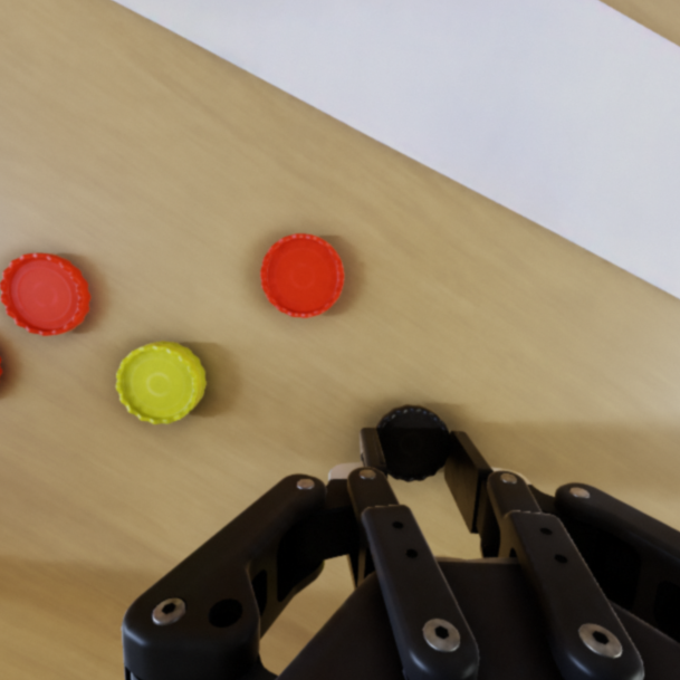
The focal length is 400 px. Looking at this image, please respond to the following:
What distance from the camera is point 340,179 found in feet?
0.50

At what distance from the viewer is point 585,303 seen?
6.25 inches

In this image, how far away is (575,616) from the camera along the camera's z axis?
0.221ft

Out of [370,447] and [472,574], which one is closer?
[472,574]

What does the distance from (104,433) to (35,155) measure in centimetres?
11.2

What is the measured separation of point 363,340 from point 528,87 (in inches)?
4.34

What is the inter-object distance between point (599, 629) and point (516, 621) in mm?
14

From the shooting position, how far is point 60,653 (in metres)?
0.20

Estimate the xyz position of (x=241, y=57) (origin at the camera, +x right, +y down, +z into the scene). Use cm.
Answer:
(-3.5, -10.1, 14.3)

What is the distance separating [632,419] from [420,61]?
0.542 ft

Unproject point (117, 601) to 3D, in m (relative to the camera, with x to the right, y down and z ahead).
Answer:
(-0.103, 0.122, 0.190)

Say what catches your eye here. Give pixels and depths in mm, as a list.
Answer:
- red disc (290, 284): 156 mm

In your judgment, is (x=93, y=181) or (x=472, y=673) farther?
(x=93, y=181)

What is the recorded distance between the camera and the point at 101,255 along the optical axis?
0.16 meters

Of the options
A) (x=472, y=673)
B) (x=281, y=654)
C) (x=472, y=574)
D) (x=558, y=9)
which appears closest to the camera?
(x=472, y=673)

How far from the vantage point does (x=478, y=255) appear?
15.6 centimetres

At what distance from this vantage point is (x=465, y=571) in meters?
0.09

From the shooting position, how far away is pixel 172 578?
0.08 meters
